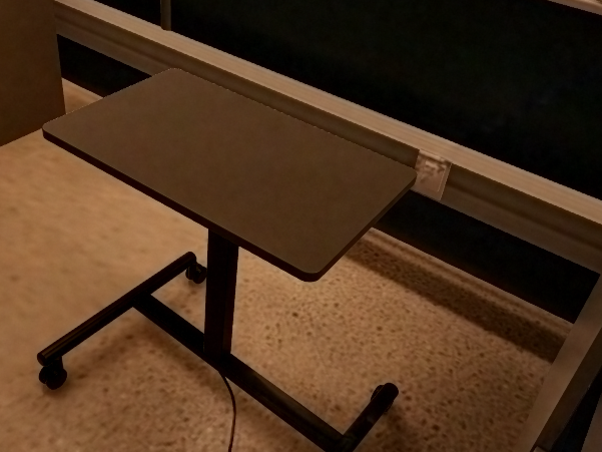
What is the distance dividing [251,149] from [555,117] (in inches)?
27.96

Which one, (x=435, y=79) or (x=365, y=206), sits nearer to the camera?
(x=365, y=206)

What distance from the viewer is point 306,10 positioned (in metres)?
1.60

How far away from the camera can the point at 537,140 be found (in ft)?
4.72

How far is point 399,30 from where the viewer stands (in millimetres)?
1491

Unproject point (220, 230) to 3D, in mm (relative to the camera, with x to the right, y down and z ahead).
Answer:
(-115, 5, 915)

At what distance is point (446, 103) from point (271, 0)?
1.736 feet

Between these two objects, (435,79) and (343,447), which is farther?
(435,79)

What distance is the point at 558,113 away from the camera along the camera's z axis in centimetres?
138.4

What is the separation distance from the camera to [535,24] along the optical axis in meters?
1.32

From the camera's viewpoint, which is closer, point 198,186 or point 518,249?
point 198,186

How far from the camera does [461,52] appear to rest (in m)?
1.44

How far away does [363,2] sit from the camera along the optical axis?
1506mm

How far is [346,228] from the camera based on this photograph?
944 mm

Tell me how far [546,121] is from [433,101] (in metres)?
0.26

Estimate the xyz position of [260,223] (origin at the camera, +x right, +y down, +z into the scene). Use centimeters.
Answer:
(-5.9, -0.4, 92.8)

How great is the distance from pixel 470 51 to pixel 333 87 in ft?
1.26

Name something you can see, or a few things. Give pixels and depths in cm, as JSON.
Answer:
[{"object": "laptop table", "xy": [271, 169], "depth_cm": 104.0}]
